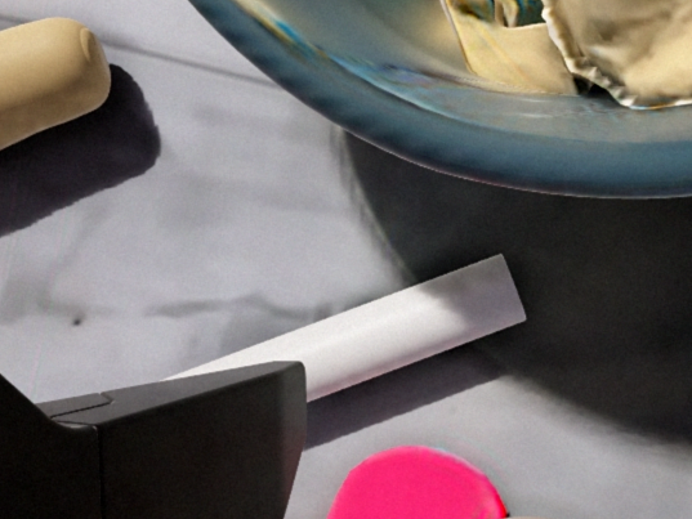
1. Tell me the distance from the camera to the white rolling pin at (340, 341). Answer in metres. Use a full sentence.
The distance between the lens and the white rolling pin at (340, 341) is 0.224 m.
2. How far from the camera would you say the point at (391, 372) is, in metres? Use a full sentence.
The depth of the point at (391, 372) is 0.242 m.
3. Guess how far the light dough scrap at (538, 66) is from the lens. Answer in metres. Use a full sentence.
The distance between the lens and the light dough scrap at (538, 66) is 0.223 m.
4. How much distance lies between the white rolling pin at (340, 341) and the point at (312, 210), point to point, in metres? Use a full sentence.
Between the white rolling pin at (340, 341) and the point at (312, 210), the distance is 0.044 m.
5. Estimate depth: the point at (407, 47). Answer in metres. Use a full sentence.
The point at (407, 47) has a depth from the camera of 0.217 m.
